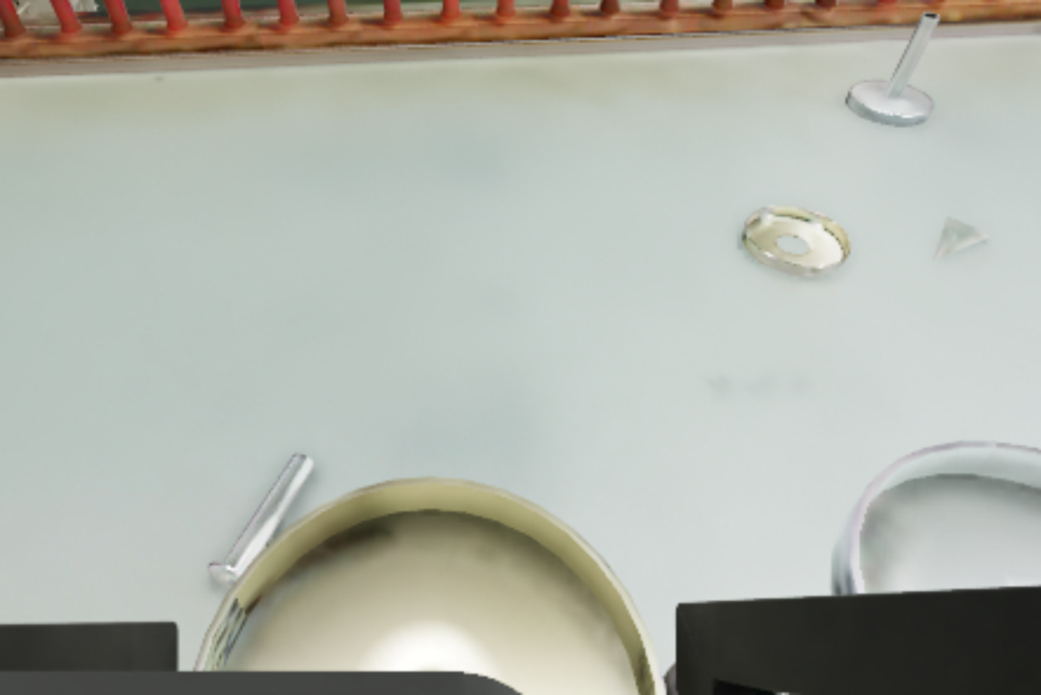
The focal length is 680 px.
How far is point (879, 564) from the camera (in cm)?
11.4
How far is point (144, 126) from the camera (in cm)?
58.0
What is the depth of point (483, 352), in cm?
39.3
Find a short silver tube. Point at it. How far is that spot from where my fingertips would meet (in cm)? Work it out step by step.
Where the fingertips would meet: pixel (427, 656), depth ≈ 10.8 cm
Short silver tube: pixel (304, 465), depth ≈ 33.0 cm
Forward = object depth - fingertip depth = 33.0 - 10.8 = 22.2 cm
Right of the fingertips ≈ -6.4 cm
Down from the fingertips ≈ 1.3 cm
Total distance = √(forward² + right² + down²) = √(22.2² + (-6.4)² + 1.3²) = 23.1 cm
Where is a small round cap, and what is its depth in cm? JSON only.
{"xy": [834, 255], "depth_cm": 44.5}
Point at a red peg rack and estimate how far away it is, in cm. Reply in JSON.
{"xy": [286, 31], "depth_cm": 64.0}
